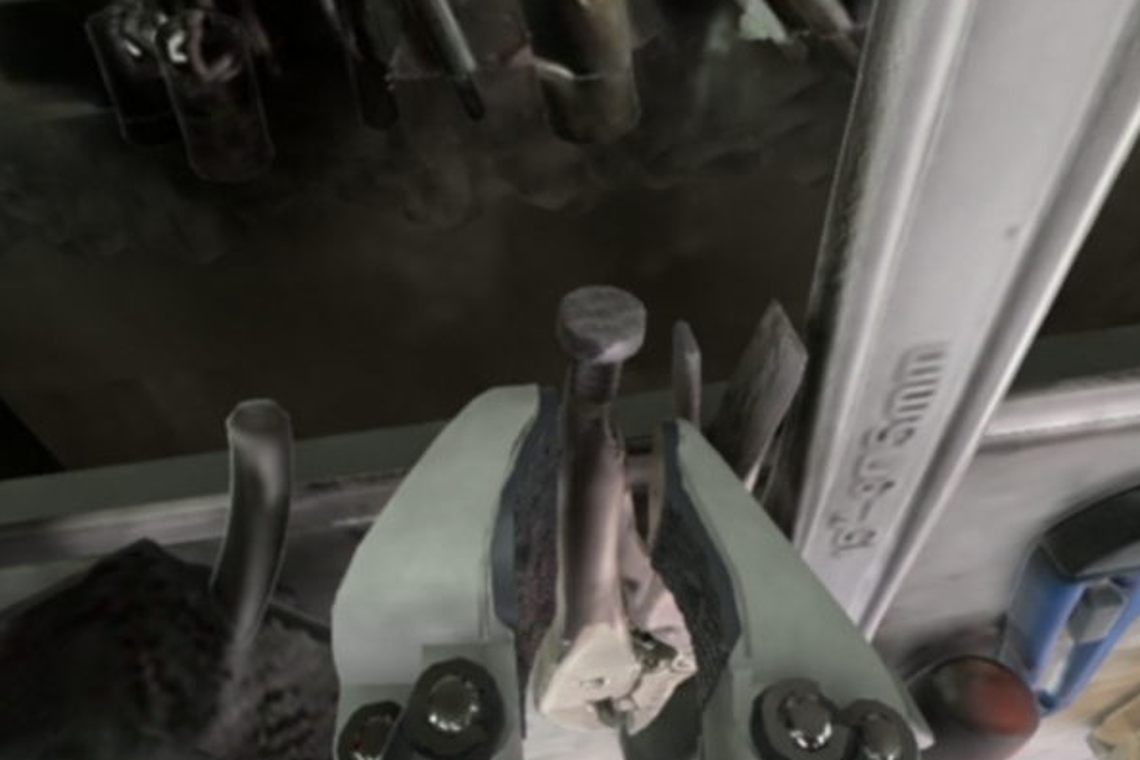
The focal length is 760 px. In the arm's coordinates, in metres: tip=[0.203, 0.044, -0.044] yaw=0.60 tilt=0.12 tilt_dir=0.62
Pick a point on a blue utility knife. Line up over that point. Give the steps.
Blue utility knife: pixel (1091, 570)
Where the gripper would land: (596, 400)
Gap right in the picture: about 0.123 m
Gap up in the picture: about -0.071 m
Picture right, in the arm's axes = (cos(yaw), sin(yaw)) = (cos(0.60), sin(0.60)) = (0.825, 0.565)
Picture up, in the arm's axes = (-sin(yaw), cos(yaw)) = (-0.565, 0.825)
Move = gap right * picture right + gap up * picture up = 0.123 * (0.825, 0.565) + (-0.071) * (-0.565, 0.825) = (0.142, 0.011) m
New position = tip + move = (0.203, 0.044) + (0.142, 0.011) = (0.345, 0.055) m
Distance to move = sqrt(0.142^2 + 0.011^2) = 0.142 m
Lined up before moving (within 0.02 m)? 0.142 >= 0.02, so no
